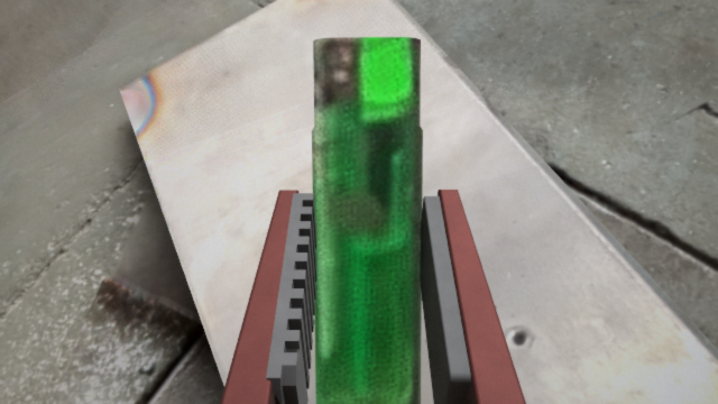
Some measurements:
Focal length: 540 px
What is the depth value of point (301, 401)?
0.082 m.
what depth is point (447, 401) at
0.079 m.
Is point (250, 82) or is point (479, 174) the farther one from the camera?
Point (250, 82).
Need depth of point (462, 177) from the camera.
0.292 m.
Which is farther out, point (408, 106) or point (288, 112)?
Point (288, 112).
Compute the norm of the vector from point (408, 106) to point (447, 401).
0.056 m.
